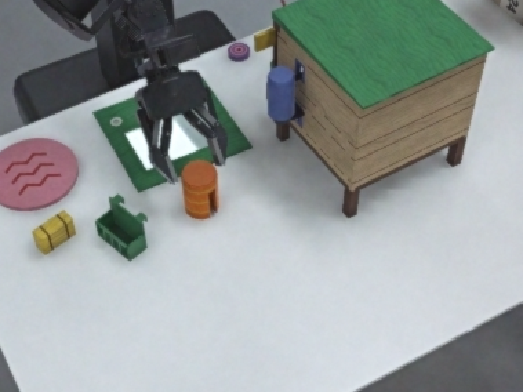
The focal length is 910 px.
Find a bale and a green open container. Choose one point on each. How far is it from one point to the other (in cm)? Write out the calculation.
Bale: pixel (62, 232), depth ≈ 117.5 cm
Green open container: pixel (126, 233), depth ≈ 118.9 cm
Difference across the image ≈ 8.2 cm
Depth difference = 118.9 - 117.5 = 1.4 cm
Straight-line distance = √(difference across the image² + depth difference²) = √(8.2² + 1.4²) = 8.3 cm
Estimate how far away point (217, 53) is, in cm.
141.6
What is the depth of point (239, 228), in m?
1.185
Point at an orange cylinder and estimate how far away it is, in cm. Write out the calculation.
Position in the image: (196, 184)
Edges: (198, 160), (202, 219)
Span in the image = √((202 - 198)² + (219 - 160)²) = 59 px
Physical span ≈ 8.0 cm
Distance from the camera = focal length · physical span / span in the image = 910 · 8.0 / 59 = 123.4 cm
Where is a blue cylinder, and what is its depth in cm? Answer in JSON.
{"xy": [283, 76], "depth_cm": 111.4}
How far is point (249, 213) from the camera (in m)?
1.201
